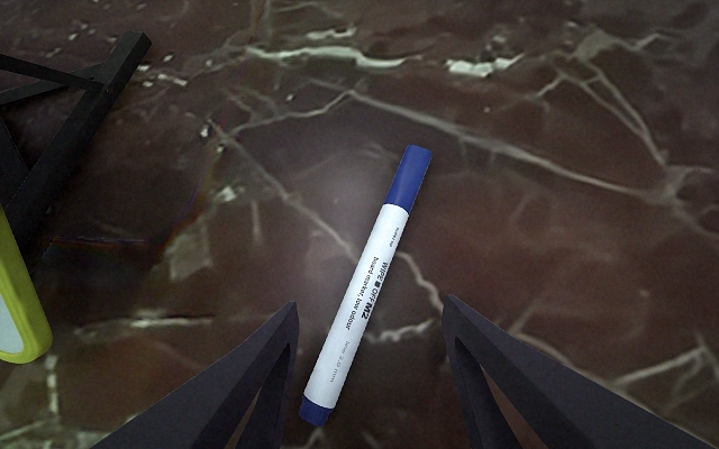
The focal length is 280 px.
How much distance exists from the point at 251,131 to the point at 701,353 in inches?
10.91

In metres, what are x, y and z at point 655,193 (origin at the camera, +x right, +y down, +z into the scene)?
(0.177, -0.018, 0.169)

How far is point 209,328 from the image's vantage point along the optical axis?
0.491ft

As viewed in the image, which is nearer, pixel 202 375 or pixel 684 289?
pixel 202 375

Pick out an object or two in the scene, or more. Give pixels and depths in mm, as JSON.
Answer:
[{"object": "blue marker cap", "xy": [400, 186], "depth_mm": 156}, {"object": "black whiteboard stand", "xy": [119, 72], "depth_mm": 193}]

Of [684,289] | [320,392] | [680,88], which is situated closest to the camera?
[320,392]

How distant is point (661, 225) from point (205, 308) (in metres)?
0.26

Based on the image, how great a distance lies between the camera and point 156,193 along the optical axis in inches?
6.85

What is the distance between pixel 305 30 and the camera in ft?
0.70

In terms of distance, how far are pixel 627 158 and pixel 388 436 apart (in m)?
0.21

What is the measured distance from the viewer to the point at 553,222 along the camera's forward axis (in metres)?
0.17

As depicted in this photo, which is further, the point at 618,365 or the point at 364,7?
the point at 364,7

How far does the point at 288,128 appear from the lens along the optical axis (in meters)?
0.19

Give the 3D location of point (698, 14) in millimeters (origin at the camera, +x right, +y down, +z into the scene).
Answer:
(254, -158, 213)

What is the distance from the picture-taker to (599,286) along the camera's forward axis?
0.15 meters

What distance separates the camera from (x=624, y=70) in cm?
19.8

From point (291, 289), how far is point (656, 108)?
26.1 centimetres

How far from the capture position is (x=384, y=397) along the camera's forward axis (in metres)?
0.14
